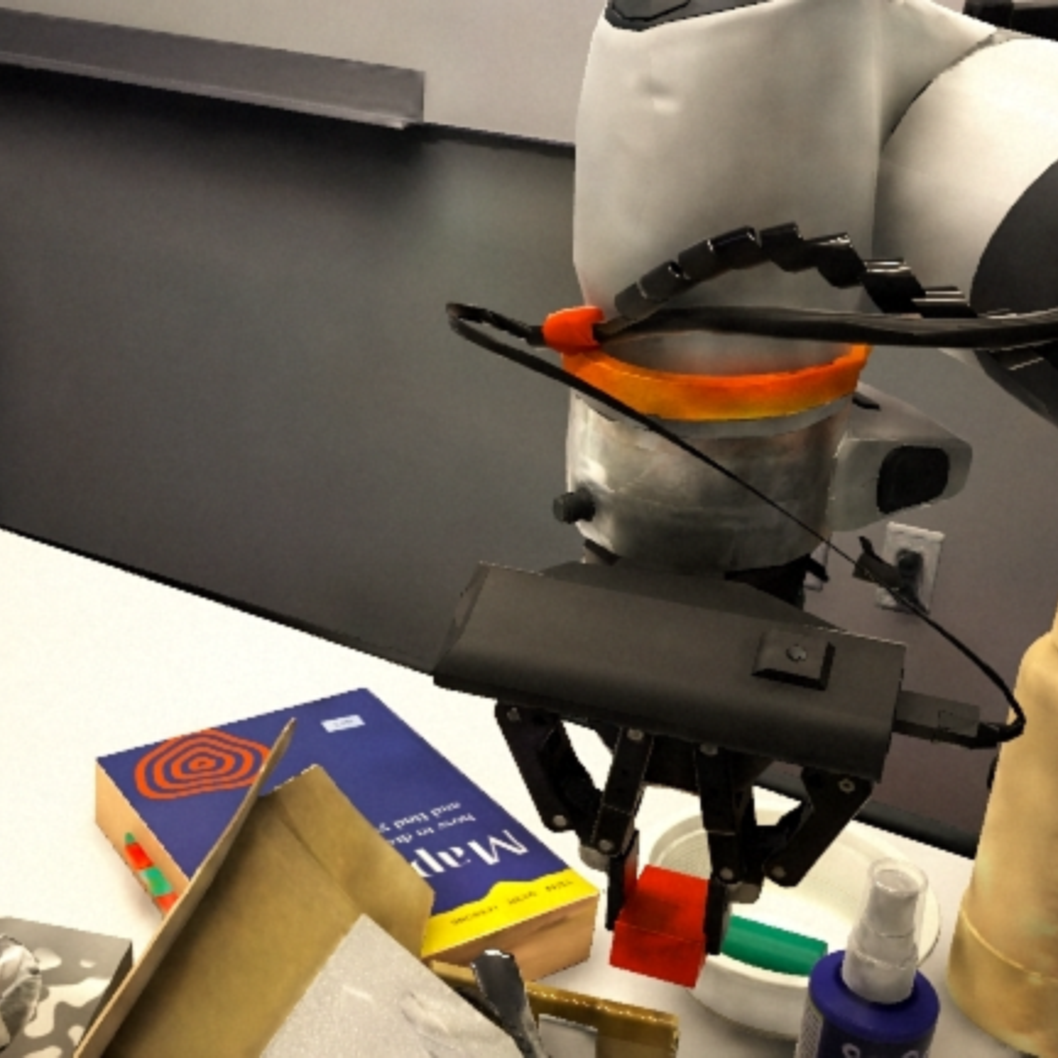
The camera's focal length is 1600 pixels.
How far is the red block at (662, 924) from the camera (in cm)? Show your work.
Real size: about 3.3 cm
Edges: (619, 914), (707, 936)
Size in pixels = sqrt((707 - 619)^2 + (936 - 914)^2) = 91 px
Depth = focal length * real size / size in pixels = 1600 * 3.3 / 91 = 58.0 cm
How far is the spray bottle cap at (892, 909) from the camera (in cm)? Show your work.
Real size: about 4.2 cm
Edges: (878, 964), (905, 860)
Size in pixels = sqrt((905 - 878)^2 + (964 - 860)^2) = 107 px
Depth = focal length * real size / size in pixels = 1600 * 4.2 / 107 = 62.8 cm
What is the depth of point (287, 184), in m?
2.341
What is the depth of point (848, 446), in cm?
49.5
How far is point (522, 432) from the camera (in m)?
2.284
